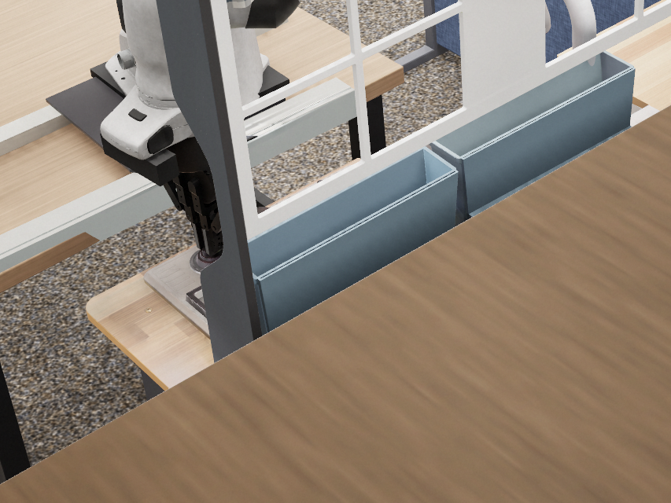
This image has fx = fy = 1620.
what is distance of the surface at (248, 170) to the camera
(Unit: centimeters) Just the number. 141
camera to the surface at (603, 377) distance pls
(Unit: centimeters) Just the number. 126
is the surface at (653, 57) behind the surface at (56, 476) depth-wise yes
